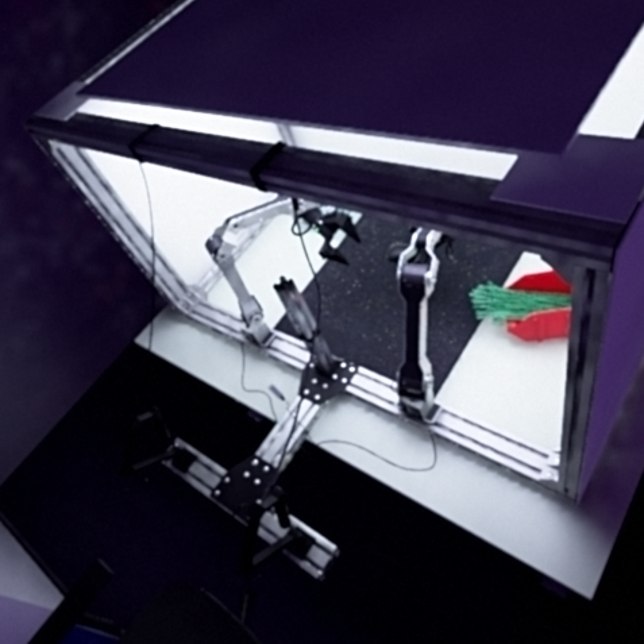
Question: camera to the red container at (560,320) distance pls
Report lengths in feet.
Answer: The red container at (560,320) lies at roughly 5 feet from the camera.

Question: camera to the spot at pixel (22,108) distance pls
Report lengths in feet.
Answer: The spot at pixel (22,108) lies at roughly 7 feet from the camera.

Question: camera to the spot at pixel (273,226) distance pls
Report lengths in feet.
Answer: The spot at pixel (273,226) lies at roughly 7 feet from the camera.

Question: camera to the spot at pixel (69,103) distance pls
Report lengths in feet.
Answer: The spot at pixel (69,103) lies at roughly 4 feet from the camera.

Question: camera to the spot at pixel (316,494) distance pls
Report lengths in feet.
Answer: The spot at pixel (316,494) lies at roughly 7 feet from the camera.

